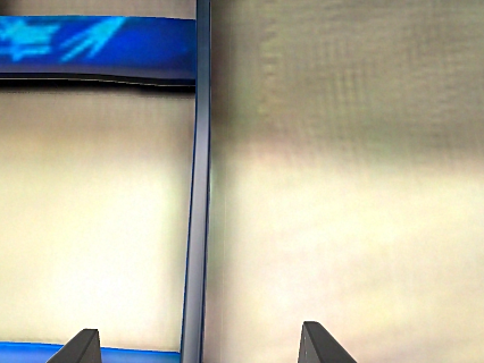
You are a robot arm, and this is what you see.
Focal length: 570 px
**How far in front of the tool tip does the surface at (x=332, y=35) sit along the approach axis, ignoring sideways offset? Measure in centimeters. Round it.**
That'd be 12 cm.

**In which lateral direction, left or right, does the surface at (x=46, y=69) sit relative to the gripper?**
left

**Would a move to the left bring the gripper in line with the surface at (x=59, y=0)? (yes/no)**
yes

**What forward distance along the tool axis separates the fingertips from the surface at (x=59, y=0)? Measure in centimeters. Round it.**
Around 13 cm to go.

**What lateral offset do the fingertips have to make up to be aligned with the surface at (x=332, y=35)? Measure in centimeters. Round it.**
4 cm right to line up with the surface at (x=332, y=35).

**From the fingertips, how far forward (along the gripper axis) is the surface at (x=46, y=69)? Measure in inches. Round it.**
3 in in the pointing direction.

